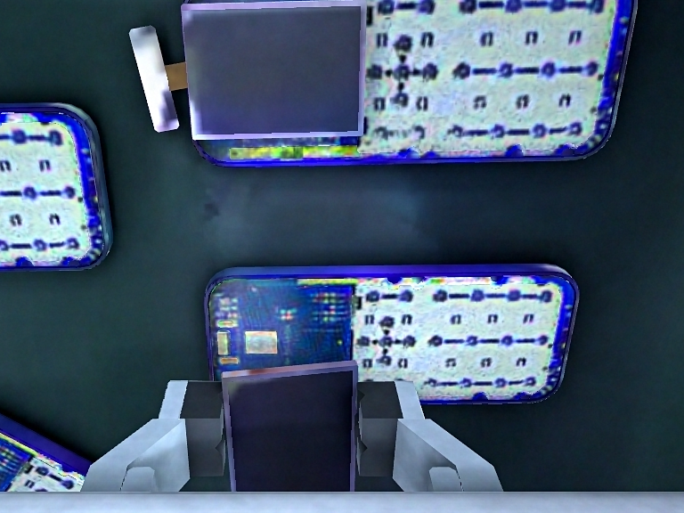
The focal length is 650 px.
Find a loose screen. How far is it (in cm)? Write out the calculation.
Pixel: (279, 47)
Edge pixels: (139, 72), (365, 67)
Apparent size = √((365 − 139)² + (72 − 67)²) = 226 px
Actual size ≈ 5.8 cm
Distance = focal length × actual size / apparent size = 650 × 5.8 / 226 = 16.7 cm
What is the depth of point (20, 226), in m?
0.19
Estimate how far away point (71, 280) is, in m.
0.21
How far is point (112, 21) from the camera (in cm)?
17.3
